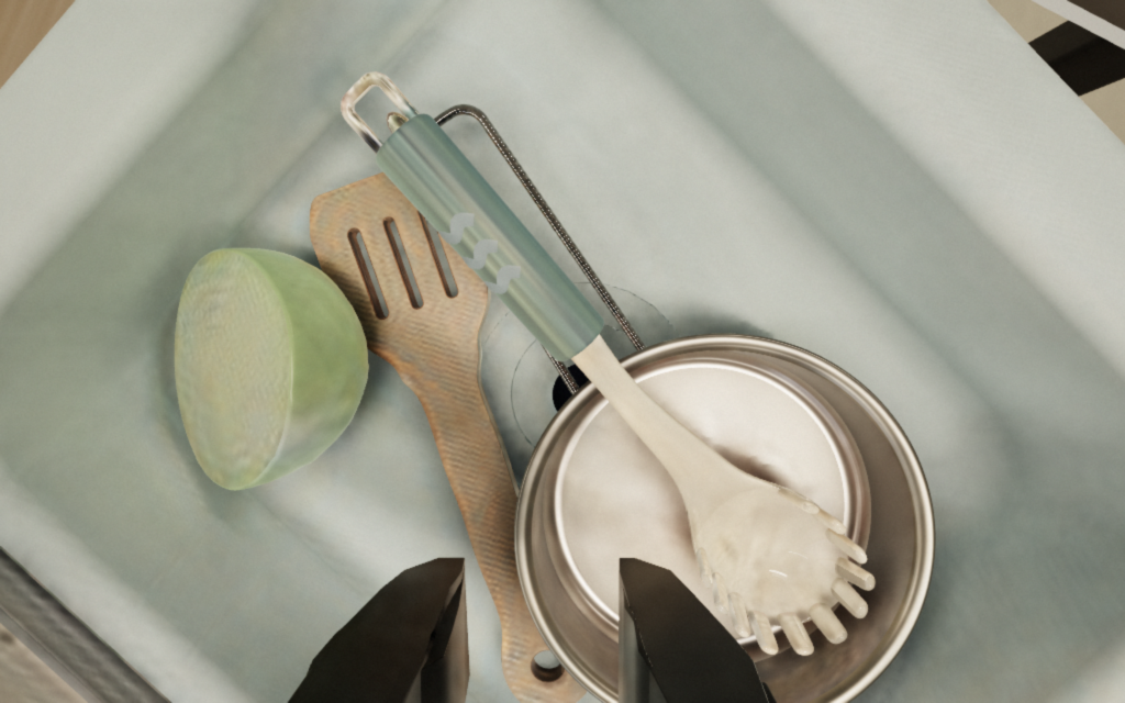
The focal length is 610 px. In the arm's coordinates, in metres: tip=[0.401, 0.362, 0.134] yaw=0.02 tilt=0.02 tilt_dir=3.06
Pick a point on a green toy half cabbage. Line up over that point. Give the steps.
Green toy half cabbage: at (283, 376)
Where the gripper would land: (556, 507)
Error right in the image ≈ -0.057 m
Error up in the image ≈ 0.044 m
Image right, in the arm's axes = (cos(yaw), sin(yaw)) = (cos(0.02), sin(0.02)) = (1.000, 0.020)
Image up, in the arm's axes = (-sin(yaw), cos(yaw)) = (-0.020, 1.000)
Move = error right × image right + error up × image up = -0.057 × (1.000, 0.020) + 0.044 × (-0.020, 1.000) = (-0.058, 0.043) m
Target = tip + move = (0.401, 0.362) + (-0.058, 0.043) = (0.343, 0.405) m
Length of the move = √((-0.058)² + 0.043²) = 0.072 m
Lined up already (within 0.02 m)? 0.072 ≥ 0.02, so no
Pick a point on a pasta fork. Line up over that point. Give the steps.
Pasta fork: at (804, 548)
Where the gripper would land: (556, 507)
Error right in the image ≈ 0.067 m
Error up in the image ≈ -0.007 m
Image right, in the arm's axes = (cos(yaw), sin(yaw)) = (cos(0.02), sin(0.02)) = (1.000, 0.020)
Image up, in the arm's axes = (-sin(yaw), cos(yaw)) = (-0.020, 1.000)
Move = error right × image right + error up × image up = 0.067 × (1.000, 0.020) + (-0.007) × (-0.020, 1.000) = (0.067, -0.006) m
Target = tip + move = (0.401, 0.362) + (0.067, -0.006) = (0.468, 0.356) m
Length of the move = √(0.067² + (-0.006)²) = 0.067 m
Lined up already (within 0.02 m)? 0.067 ≥ 0.02, so no
